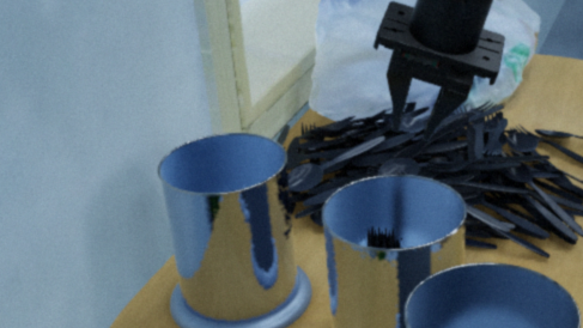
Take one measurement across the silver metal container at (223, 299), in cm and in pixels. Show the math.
Physical size ≈ 12.2 cm
Opposite edges: (172, 243), (293, 232)
Apparent size = sqrt((293 - 172)^2 + (243 - 232)^2) = 121 px
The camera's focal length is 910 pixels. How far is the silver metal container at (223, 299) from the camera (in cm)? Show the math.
Depth = focal length * physical size / apparent size = 910 * 12.2 / 121 = 91.8 cm
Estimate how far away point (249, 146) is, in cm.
96.7
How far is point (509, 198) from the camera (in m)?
1.109
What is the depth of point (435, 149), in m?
1.169
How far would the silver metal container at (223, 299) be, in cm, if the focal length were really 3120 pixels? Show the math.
Depth = focal length * physical size / apparent size = 3120 * 12.2 / 121 = 314.6 cm
